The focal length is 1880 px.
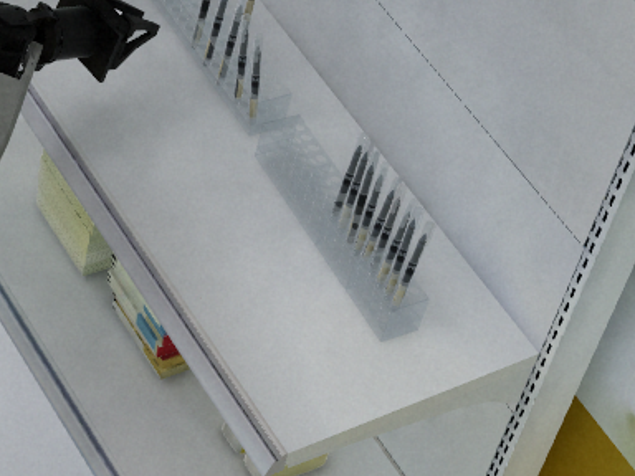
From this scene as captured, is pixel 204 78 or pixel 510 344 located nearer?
pixel 510 344

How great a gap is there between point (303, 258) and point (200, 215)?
0.421 ft

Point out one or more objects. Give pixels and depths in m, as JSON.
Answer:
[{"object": "clear pen holder", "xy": [286, 159], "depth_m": 2.173}]

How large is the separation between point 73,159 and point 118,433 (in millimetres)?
443

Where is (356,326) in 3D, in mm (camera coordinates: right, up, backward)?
(43, -99, -2099)

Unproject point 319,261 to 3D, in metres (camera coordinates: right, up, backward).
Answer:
(0.003, -0.027, -2.152)

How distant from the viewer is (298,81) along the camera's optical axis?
234.5 cm

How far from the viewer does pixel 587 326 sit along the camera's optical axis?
6.896 feet

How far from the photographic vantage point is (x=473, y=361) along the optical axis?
209.9 centimetres

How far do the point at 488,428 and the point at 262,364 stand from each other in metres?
0.373

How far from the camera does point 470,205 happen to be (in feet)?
7.080

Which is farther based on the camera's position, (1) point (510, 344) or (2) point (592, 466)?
(2) point (592, 466)

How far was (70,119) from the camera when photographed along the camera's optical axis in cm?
222.2

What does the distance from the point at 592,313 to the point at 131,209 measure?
0.533m

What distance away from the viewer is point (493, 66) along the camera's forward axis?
2.031m

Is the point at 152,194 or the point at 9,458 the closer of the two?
the point at 152,194

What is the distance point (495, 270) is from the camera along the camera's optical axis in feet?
7.071

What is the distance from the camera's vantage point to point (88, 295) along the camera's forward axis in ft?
8.548
